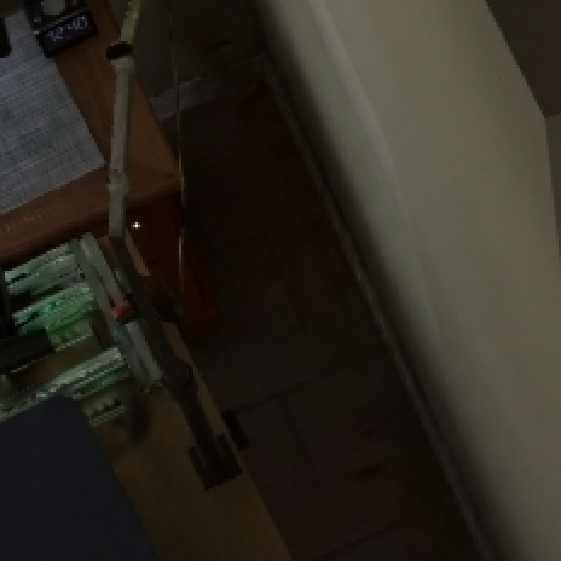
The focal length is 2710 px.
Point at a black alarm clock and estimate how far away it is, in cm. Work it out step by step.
Location: (66, 25)
Edge pixels: (31, 31), (86, 4)
Size in pixels = √((86 - 31)² + (31 - 4)²) = 61 px
True size ≈ 9.9 cm
Distance from the camera = focal length × true size / size in pixels = 2710 × 9.9 / 61 = 439.8 cm
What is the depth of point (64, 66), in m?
4.392
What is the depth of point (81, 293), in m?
4.058
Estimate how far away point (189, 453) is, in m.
3.928
